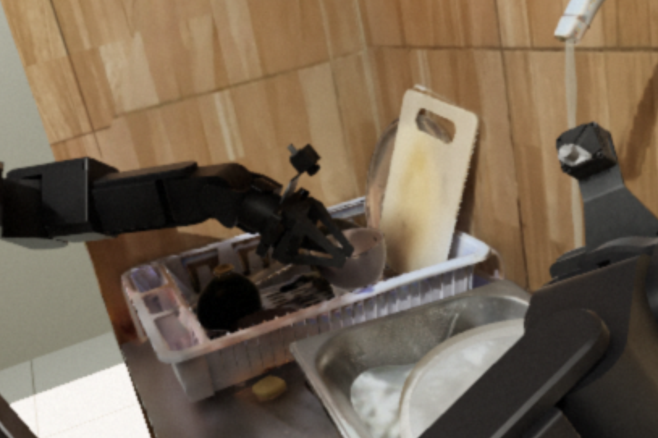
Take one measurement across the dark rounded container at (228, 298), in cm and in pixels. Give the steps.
True size ≈ 10.0 cm
Edges: (209, 324), (246, 276)
Size in pixels = √((246 - 209)² + (324 - 276)²) = 61 px
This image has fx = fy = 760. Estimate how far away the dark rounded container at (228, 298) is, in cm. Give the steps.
Distance = focal length · true size / size in pixels = 760 · 10.0 / 61 = 124.6 cm
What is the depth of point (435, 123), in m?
1.17
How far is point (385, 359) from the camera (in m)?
0.90
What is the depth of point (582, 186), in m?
0.47
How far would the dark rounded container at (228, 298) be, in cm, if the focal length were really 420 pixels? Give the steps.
Distance = focal length · true size / size in pixels = 420 · 10.0 / 61 = 68.9 cm
